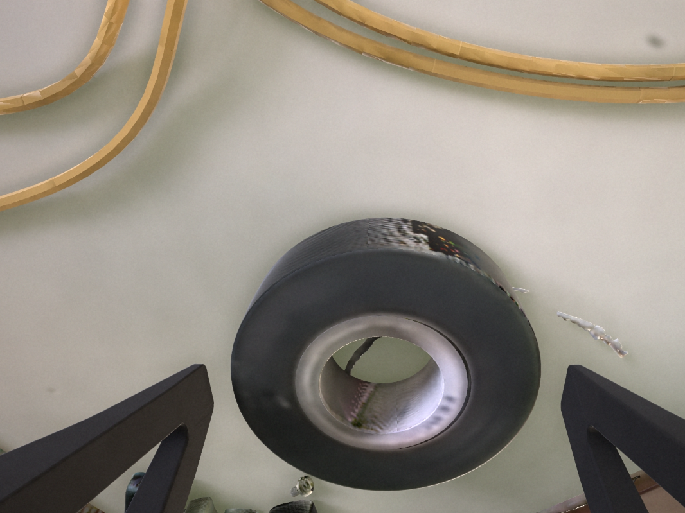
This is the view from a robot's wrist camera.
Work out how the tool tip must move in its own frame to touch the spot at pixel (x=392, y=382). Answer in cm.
Using the gripper's own axes, the move from the fingertips to the spot at pixel (x=392, y=382) is 0.2 cm to the right, 1.4 cm down and 1.6 cm forward.
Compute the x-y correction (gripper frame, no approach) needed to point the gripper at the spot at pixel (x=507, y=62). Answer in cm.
In the gripper frame, pointing the fingers straight at the spot at pixel (x=507, y=62) calls for a shift of 2.5 cm to the right and 7.5 cm up.
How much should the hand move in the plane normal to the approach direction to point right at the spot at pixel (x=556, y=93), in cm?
Move the gripper 3.6 cm to the right and 6.9 cm up.
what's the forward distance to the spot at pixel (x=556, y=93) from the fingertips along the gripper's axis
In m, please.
0.013 m or so.
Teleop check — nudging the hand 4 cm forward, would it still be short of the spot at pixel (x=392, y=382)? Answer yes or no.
no
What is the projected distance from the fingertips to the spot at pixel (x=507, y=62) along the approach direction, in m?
0.012 m more.
